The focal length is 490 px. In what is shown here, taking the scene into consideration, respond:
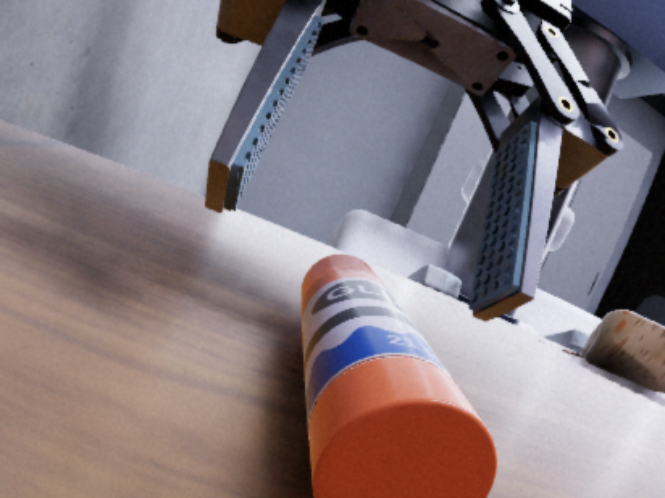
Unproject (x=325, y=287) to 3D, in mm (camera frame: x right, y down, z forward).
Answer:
(-2, 10, 122)

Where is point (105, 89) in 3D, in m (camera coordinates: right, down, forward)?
(-0.407, -0.296, 0.801)

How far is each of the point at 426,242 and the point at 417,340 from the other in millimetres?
626

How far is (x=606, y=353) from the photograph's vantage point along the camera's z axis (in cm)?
34.9

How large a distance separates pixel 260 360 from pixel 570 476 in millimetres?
92

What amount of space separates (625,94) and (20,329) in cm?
91.6

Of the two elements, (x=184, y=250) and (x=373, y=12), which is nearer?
(x=373, y=12)

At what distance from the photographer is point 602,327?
0.348 m

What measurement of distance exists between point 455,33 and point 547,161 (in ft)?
0.180

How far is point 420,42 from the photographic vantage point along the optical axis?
0.164 metres

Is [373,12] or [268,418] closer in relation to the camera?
[268,418]

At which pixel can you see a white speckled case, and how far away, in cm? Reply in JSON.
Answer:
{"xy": [644, 355], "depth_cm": 34.1}

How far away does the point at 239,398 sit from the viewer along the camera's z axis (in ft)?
0.305

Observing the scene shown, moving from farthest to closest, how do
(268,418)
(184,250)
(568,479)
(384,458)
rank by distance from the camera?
1. (184,250)
2. (568,479)
3. (268,418)
4. (384,458)

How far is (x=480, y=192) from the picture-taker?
672 millimetres

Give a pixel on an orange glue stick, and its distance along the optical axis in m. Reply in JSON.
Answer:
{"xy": [372, 406], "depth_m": 0.059}

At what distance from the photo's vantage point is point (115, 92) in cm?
84.7

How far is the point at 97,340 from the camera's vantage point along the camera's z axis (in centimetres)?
9.0

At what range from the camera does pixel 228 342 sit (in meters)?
0.118
